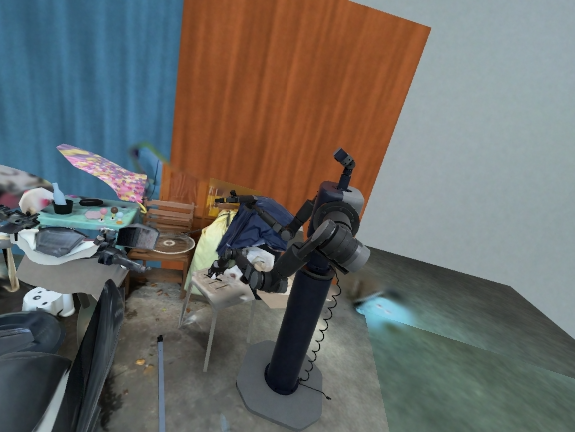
**From this vantage point, how far off is the long blue-grey strip near (160, 357)?**
The long blue-grey strip near (160, 357) appears at a camera distance of 146 centimeters.

**Estimate the real-world distance between point (75, 407) and the cream plastic seat near (228, 297).**
As the crow flies, point (75, 407) to the cream plastic seat near (228, 297) is 78 centimeters.

**How much distance separates the camera from the white scooter near (56, 266)?**
In camera coordinates, the white scooter near (56, 266) has a depth of 88 centimeters.

**Guess how far the wooden slatted chair near (175, 214) is from the lens.**
From where the picture was taken, the wooden slatted chair near (175, 214) is about 205 centimeters away.

